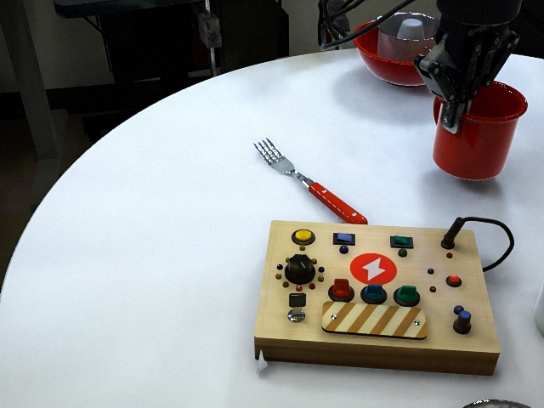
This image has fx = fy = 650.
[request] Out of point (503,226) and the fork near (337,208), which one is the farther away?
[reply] fork near (337,208)
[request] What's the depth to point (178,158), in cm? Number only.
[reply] 78.1
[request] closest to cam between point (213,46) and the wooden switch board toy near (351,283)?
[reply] wooden switch board toy near (351,283)
